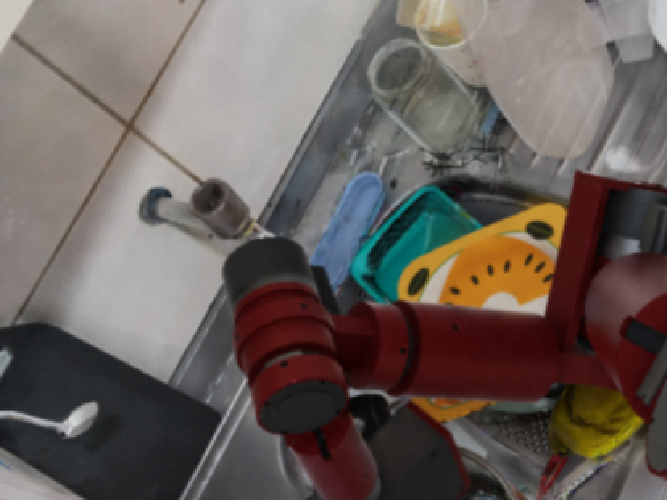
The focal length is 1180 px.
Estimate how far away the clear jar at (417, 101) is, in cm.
125.9
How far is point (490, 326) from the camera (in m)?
0.793
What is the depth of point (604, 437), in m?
1.085
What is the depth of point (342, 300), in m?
1.325
